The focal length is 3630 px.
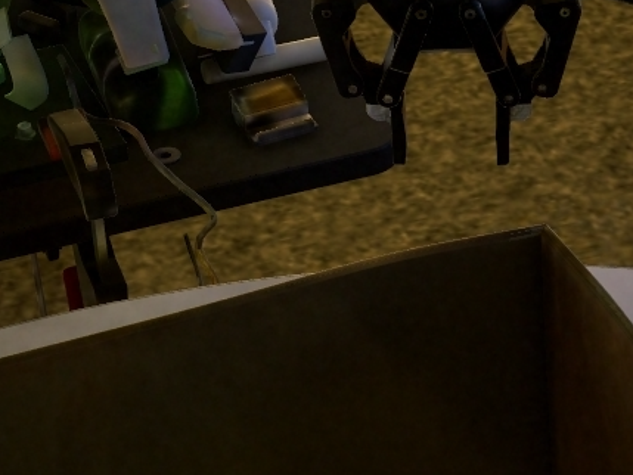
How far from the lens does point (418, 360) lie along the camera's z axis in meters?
1.736

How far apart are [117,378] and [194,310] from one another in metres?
0.047

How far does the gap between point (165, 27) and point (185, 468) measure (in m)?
0.656

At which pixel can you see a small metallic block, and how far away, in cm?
(282, 96), 226.9 cm

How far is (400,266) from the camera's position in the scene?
1.710 m

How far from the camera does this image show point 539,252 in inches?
68.19

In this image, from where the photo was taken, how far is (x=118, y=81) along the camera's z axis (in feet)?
7.455

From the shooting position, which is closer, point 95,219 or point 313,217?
point 95,219

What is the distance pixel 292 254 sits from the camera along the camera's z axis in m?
3.476

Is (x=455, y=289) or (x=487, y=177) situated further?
(x=487, y=177)

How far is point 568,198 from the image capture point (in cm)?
352.2

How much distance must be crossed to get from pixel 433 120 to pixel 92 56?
1.372m

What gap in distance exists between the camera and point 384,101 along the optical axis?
74.24 inches

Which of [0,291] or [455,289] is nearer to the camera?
[455,289]

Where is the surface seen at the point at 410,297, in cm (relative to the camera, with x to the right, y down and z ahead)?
(4.5, 2.8, 172.0)

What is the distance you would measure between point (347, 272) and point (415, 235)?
1.788 m

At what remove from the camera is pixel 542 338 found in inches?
69.08

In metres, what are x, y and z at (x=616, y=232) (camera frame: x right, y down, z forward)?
(0.287, -0.005, 3.467)
